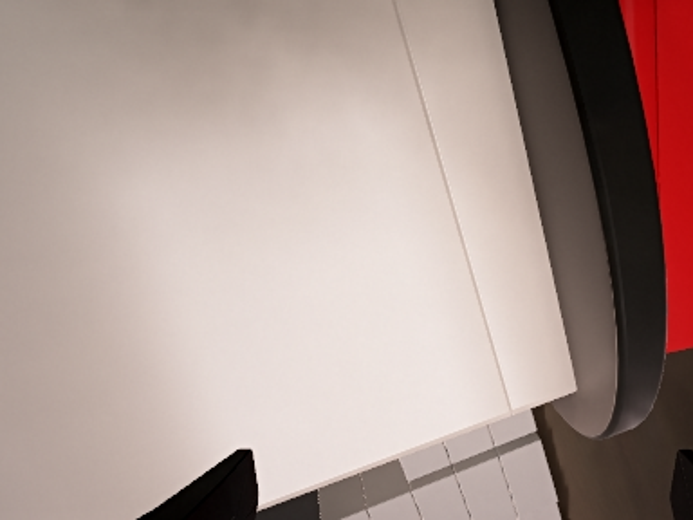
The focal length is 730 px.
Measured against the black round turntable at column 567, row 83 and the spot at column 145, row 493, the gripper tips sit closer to the black round turntable at column 567, row 83.
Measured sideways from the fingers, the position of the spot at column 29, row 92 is 13 cm left.
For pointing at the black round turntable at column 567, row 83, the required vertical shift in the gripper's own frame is up.
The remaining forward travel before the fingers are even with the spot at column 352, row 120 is 12 cm.
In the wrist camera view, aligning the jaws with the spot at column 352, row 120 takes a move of 4 cm left and 5 cm up.
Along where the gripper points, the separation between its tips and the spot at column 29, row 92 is 9 cm.
